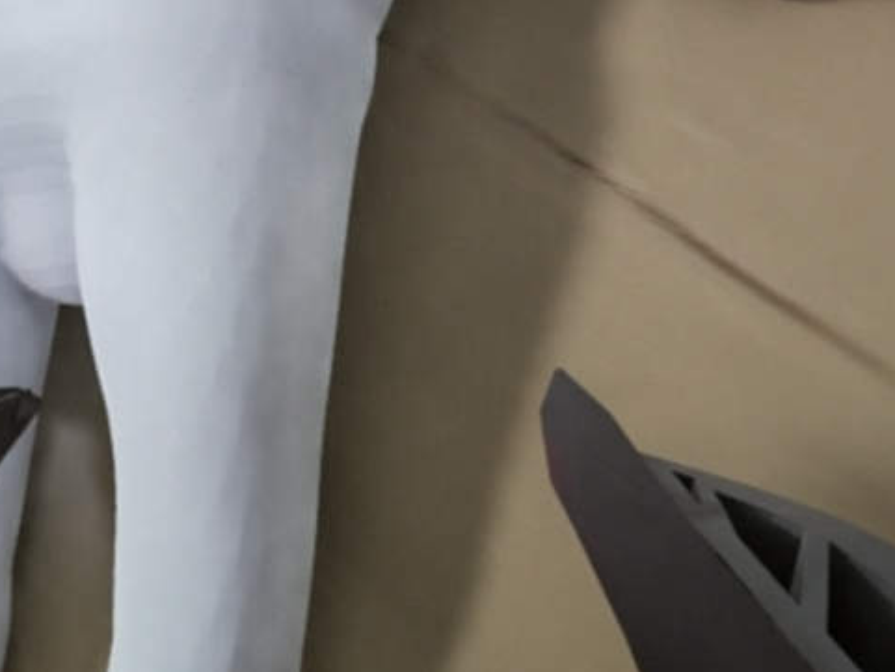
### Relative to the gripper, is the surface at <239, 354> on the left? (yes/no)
yes

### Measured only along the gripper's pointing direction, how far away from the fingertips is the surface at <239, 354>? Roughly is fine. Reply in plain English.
The surface at <239, 354> is 5 centimeters ahead.

